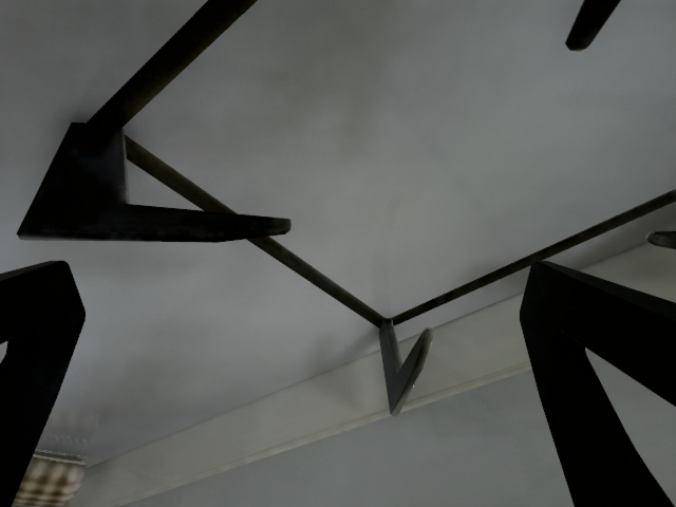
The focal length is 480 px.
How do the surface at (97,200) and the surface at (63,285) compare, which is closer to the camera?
That would be the surface at (63,285).
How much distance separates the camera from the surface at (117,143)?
It's about 17.9cm away.
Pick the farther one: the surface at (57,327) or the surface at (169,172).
That's the surface at (169,172).
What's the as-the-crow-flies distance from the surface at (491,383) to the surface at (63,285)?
The distance is about 25.8cm.
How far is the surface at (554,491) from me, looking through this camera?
The depth is 24.3cm.
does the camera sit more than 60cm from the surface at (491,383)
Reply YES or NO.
NO
